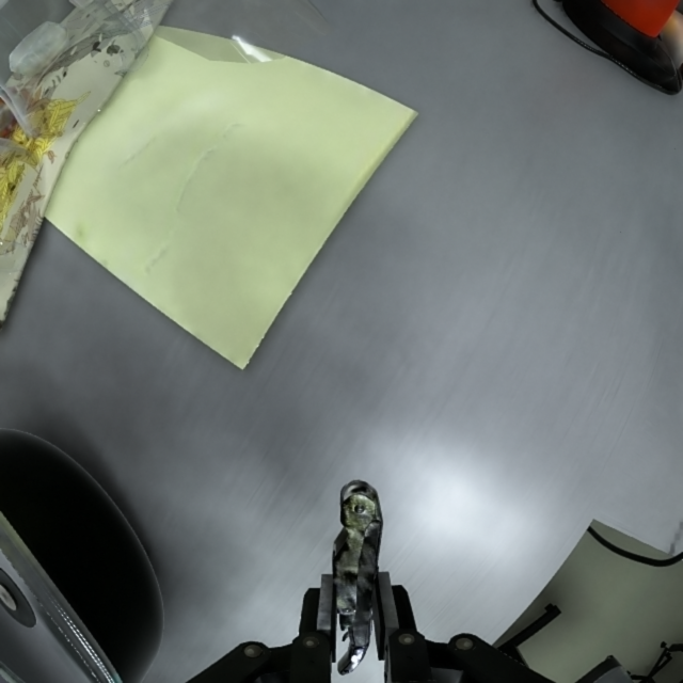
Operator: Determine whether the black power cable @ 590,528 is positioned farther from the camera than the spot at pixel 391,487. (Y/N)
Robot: Y
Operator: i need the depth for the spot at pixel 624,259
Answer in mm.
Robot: It's 206 mm away.
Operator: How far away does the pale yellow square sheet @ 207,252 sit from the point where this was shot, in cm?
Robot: 20.5 cm.
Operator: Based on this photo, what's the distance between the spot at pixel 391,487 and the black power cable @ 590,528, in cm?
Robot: Around 40.1 cm, point to point.
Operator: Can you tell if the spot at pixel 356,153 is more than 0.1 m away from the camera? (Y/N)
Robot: Y
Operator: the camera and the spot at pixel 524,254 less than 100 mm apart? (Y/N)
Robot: N
